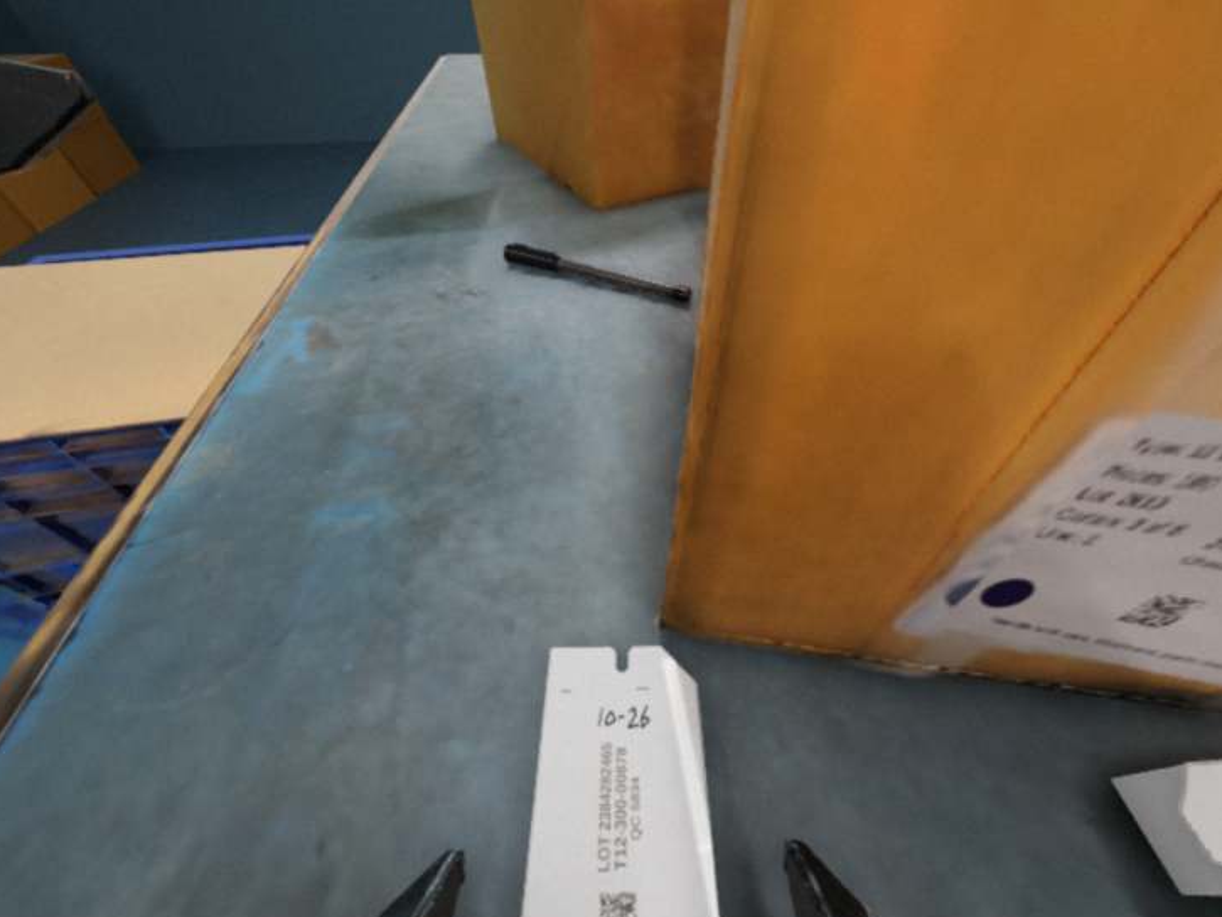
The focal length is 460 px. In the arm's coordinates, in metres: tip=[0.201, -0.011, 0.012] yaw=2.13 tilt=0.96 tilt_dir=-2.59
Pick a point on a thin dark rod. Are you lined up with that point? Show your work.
Thin dark rod: pixel (678, 292)
Where the gripper would land if lowered vertically: (623, 848)
Offset right in the image ≈ 0.029 m
Offset up in the image ≈ 0.272 m
Image right, in the arm's axes = (cos(yaw), sin(yaw)) = (cos(2.13), sin(2.13)) = (-0.531, 0.848)
Image up, in the arm's axes = (-sin(yaw), cos(yaw)) = (-0.848, -0.531)
Move = offset right * image right + offset up * image up = 0.029 * (-0.531, 0.848) + 0.272 * (-0.848, -0.531) = (-0.246, -0.120) m
Target = tip + move = (0.201, -0.011) + (-0.246, -0.120) = (-0.045, -0.131) m
Length of the move = sqrt((-0.246)^2 + (-0.120)^2) = 0.274 m
Lined up (within 0.02 m)? 0.274 >= 0.02, so no
